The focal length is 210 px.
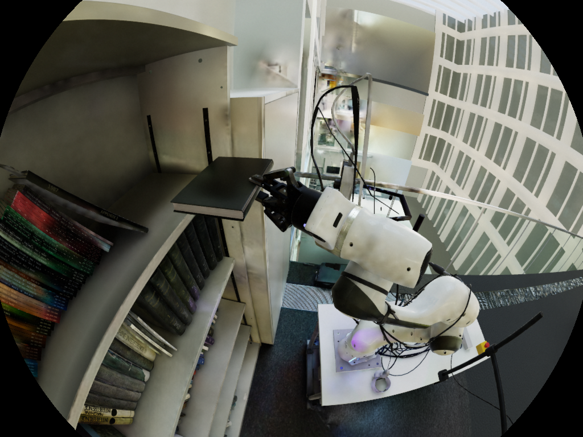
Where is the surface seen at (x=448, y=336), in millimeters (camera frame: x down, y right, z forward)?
(317, 425, 386)

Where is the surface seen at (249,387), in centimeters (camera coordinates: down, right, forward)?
(129.5, -32.5, 121.0)

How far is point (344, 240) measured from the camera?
283 mm

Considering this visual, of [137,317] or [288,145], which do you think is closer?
[137,317]

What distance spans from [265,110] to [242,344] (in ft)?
4.356

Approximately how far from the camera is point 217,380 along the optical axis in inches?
28.40

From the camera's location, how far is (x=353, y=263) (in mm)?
354

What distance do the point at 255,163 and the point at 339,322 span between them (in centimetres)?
99.1

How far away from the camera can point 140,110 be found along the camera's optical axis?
0.503 meters

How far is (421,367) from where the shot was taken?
792 millimetres

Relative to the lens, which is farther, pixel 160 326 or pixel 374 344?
pixel 374 344

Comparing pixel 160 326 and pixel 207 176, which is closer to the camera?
pixel 207 176

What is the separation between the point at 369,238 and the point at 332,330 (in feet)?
3.165

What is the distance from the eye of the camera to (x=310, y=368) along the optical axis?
4.502 ft

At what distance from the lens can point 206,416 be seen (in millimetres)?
565

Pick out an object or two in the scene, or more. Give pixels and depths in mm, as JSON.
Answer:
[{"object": "black book", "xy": [224, 190], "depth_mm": 379}, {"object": "dark volume", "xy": [189, 260], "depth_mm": 611}, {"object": "dark red journal issue", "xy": [91, 248], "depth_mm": 279}, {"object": "green journal issue", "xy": [70, 255], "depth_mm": 222}]

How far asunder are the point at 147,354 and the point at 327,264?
0.607 meters

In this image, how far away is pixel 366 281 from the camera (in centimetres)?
32.0
